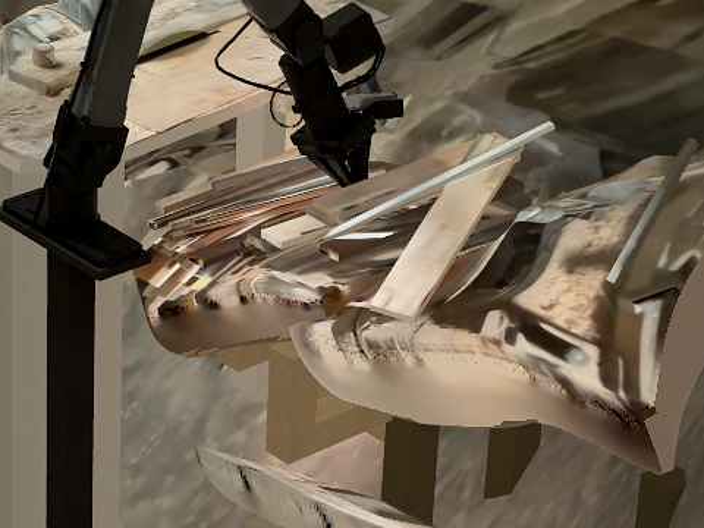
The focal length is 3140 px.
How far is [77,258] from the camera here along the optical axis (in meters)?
3.763

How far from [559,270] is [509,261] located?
0.291 feet

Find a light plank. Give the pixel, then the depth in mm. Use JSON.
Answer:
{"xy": [421, 275], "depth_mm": 3772}

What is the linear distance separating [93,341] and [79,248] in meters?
0.173

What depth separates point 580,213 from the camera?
379.4cm

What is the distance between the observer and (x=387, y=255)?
3911 millimetres

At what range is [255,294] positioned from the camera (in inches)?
151.63

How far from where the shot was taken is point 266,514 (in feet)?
12.478

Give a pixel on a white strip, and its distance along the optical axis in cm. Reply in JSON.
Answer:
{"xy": [338, 232], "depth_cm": 384.5}

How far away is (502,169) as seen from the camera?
3.887 m

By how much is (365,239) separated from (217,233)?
0.858 ft

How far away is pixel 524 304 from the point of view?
143.87 inches

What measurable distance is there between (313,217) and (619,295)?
44.7cm

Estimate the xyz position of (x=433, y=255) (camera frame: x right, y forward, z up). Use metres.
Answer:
(0.098, 3.793, 0.010)

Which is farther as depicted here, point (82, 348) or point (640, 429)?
point (82, 348)

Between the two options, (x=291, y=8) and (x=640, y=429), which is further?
(x=291, y=8)

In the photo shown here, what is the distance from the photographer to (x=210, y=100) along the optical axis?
4171mm

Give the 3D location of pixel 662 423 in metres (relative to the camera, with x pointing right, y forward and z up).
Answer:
(0.348, 3.513, -0.178)
